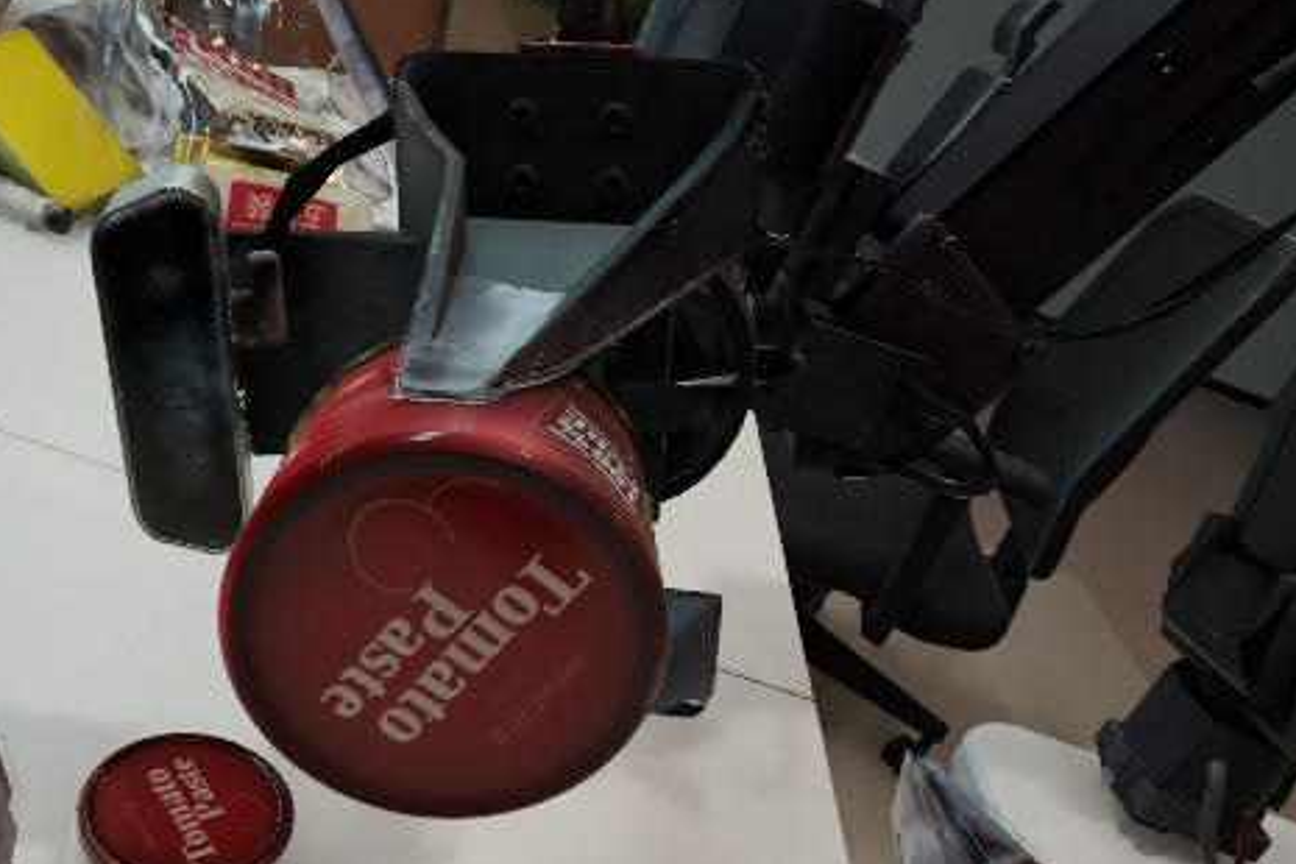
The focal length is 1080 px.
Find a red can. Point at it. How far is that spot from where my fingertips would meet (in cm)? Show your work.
Where the fingertips would meet: at (461, 795), depth ≈ 10.9 cm
Red can: at (497, 670), depth ≈ 12.6 cm
Forward = object depth − fingertip depth = 12.6 − 10.9 = 1.7 cm
Right of the fingertips ≈ 0.3 cm
Down from the fingertips ≈ -1.0 cm
Straight-line distance = √(forward² + right² + down²) = √(1.7² + 0.3² + (-1.0)²) = 2.0 cm
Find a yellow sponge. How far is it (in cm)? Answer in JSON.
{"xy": [9, 85], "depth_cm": 62.5}
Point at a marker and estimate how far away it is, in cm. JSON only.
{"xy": [20, 204], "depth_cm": 61.4}
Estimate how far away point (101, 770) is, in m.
0.270
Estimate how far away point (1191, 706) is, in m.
0.454
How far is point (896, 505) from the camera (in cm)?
164.1
